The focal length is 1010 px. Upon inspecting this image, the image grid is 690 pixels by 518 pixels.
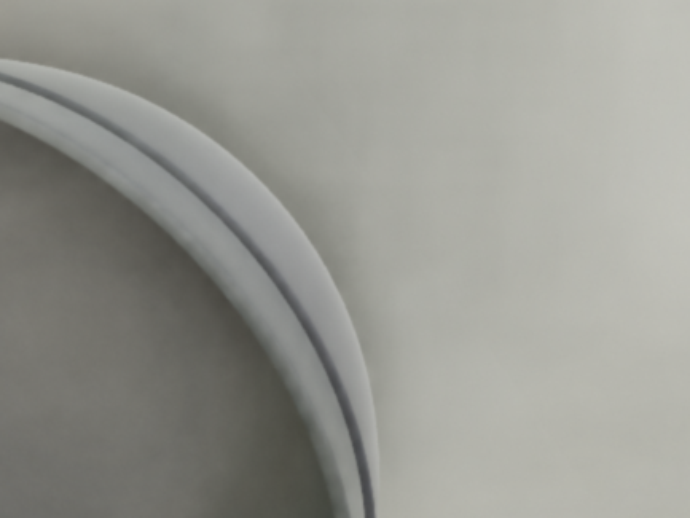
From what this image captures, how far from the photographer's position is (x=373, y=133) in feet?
0.74

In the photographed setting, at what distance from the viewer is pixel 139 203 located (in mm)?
153

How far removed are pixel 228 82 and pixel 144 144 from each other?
0.218 feet

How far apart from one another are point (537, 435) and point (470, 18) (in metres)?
0.10

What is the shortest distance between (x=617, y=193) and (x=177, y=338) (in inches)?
4.07

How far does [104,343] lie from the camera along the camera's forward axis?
0.789ft

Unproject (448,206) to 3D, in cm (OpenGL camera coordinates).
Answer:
(2.3, 1.2, -22.7)

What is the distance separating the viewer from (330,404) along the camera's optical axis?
0.17m

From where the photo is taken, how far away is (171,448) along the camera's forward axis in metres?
0.25

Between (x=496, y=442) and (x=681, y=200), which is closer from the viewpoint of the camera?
(x=681, y=200)

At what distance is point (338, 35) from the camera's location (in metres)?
0.22

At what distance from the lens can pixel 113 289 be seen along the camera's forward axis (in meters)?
0.23

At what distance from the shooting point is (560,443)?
240mm

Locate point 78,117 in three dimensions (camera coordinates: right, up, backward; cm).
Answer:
(-4.4, 2.3, -16.4)

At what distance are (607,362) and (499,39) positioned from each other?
0.252 ft

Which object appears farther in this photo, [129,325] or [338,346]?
[129,325]

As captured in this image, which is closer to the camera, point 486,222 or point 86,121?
point 86,121
